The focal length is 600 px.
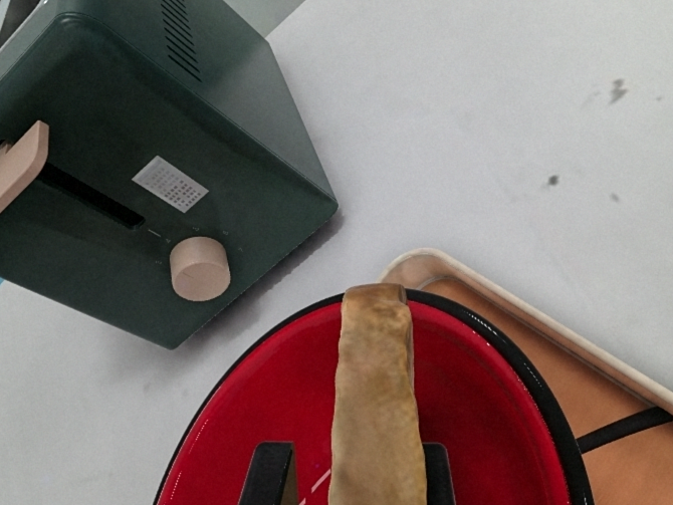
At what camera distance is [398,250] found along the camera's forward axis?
293 millimetres

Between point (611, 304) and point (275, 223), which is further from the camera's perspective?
point (275, 223)

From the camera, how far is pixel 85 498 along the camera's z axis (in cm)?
36.7

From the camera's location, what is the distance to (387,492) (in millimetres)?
93

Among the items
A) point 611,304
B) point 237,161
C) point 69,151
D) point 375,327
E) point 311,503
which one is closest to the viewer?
point 375,327

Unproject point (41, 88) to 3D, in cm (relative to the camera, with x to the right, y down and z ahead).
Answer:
(-11.1, -6.2, 23.9)

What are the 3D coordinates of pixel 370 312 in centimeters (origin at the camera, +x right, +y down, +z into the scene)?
(0.7, 1.2, 12.0)

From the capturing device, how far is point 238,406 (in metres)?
0.22

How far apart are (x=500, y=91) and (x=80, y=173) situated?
0.20m

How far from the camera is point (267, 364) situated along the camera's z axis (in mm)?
219

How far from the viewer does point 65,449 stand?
40.8 centimetres

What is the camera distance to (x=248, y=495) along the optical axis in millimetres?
105

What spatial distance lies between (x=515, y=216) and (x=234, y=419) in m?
0.14

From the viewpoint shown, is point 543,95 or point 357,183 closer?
point 543,95

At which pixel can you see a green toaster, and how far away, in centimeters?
[111, 135], 25.8 centimeters

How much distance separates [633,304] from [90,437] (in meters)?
0.34

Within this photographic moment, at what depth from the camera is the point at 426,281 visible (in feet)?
0.87

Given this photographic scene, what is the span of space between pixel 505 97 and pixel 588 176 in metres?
0.07
